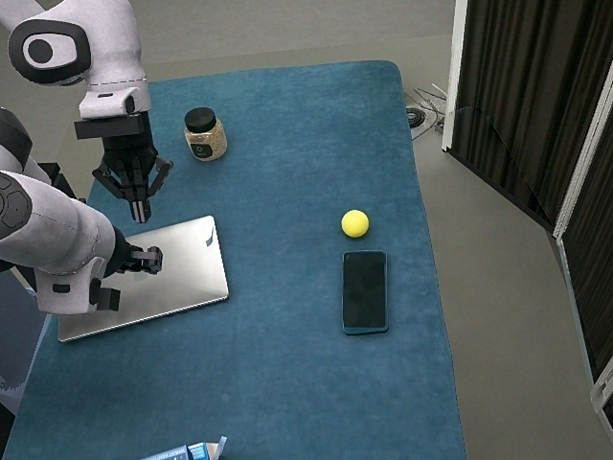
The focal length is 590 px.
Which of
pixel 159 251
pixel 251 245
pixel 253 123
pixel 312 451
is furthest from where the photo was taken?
pixel 253 123

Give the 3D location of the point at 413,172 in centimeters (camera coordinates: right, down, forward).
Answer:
(22.2, -11.9, 122.2)

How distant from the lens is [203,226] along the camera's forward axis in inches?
45.91

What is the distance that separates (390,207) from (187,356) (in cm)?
48.1

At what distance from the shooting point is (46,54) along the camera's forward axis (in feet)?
2.65

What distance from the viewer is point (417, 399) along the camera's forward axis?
901 millimetres

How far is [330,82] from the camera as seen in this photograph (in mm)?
1457

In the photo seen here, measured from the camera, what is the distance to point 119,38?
83.4 centimetres

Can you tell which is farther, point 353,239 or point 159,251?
point 353,239

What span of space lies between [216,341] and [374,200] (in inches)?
16.64

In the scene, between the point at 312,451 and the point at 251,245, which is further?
the point at 251,245

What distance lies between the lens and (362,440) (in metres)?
0.87

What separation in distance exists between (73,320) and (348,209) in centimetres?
55.3

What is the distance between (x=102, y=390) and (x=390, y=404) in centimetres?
46.9

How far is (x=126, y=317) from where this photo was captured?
1.04 metres

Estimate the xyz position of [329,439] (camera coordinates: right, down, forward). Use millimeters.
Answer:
(34, 312, 874)

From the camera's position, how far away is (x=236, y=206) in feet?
3.97
